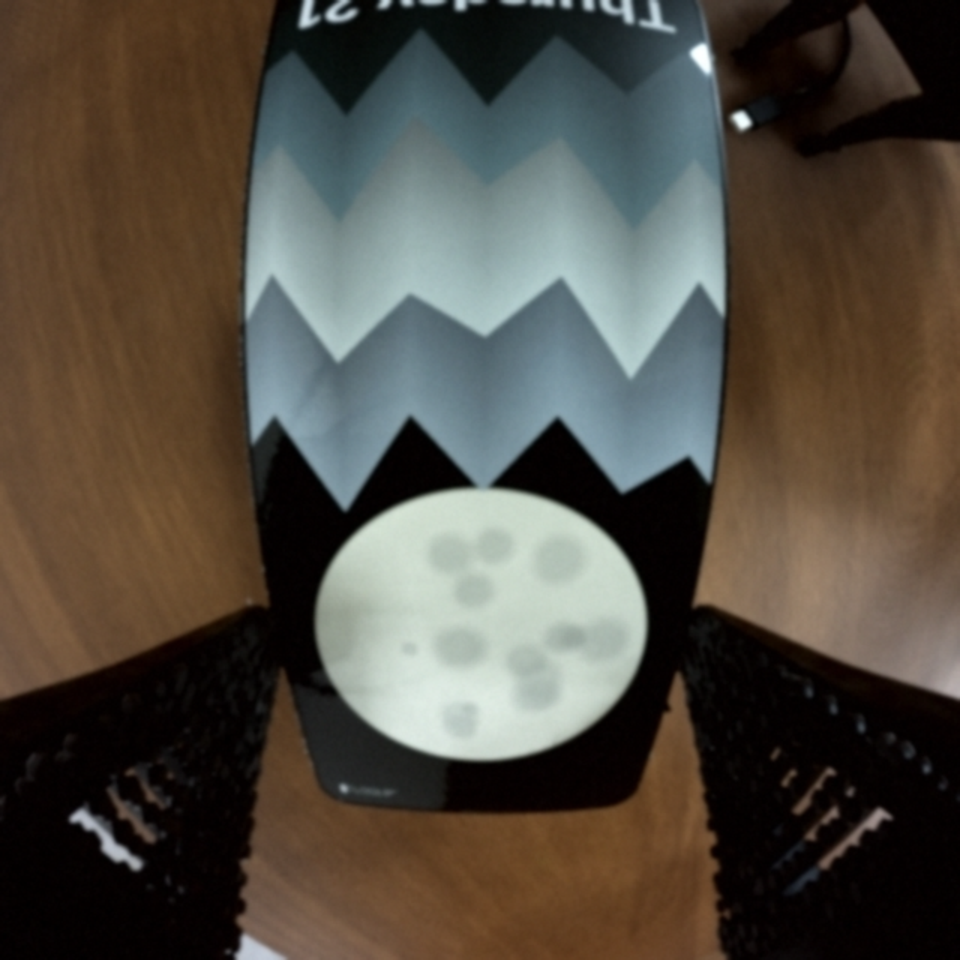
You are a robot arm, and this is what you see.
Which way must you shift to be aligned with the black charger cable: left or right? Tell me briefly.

I'm going with right.

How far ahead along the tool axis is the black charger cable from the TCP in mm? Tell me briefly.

The black charger cable is 103 mm ahead.

